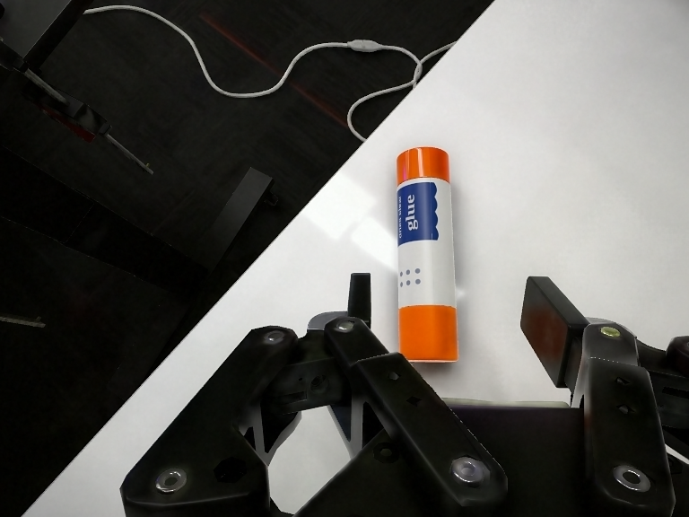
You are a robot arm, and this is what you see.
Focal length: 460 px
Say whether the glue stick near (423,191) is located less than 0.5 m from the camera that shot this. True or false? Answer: True
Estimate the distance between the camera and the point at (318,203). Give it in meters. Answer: 0.250
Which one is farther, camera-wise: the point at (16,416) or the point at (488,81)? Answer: point at (16,416)
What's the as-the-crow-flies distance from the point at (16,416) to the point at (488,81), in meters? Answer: 1.289
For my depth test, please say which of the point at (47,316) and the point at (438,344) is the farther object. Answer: point at (47,316)
